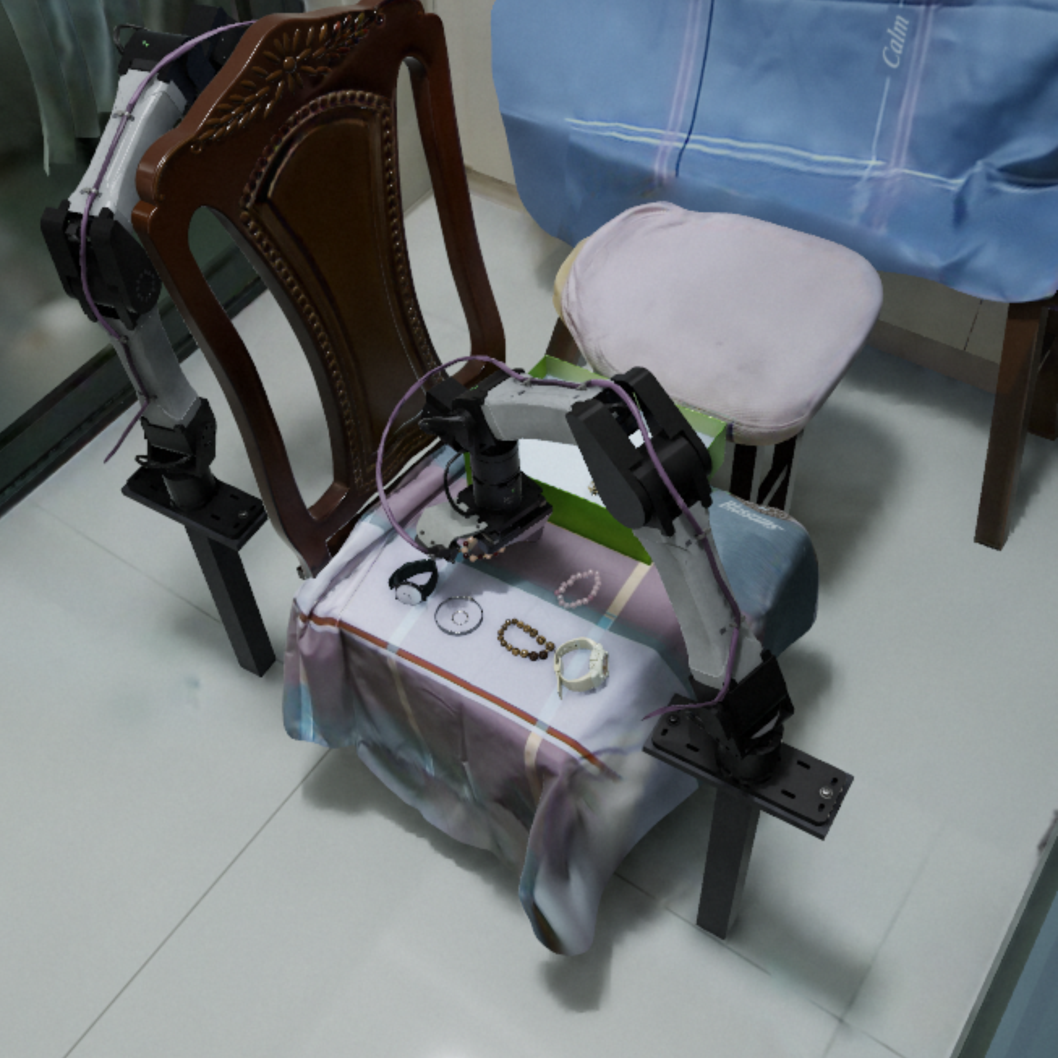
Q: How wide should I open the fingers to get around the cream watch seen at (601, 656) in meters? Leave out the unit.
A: 0.06
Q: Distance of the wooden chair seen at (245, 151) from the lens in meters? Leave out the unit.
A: 1.22
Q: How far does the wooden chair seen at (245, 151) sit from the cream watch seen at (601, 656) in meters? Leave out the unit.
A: 0.67
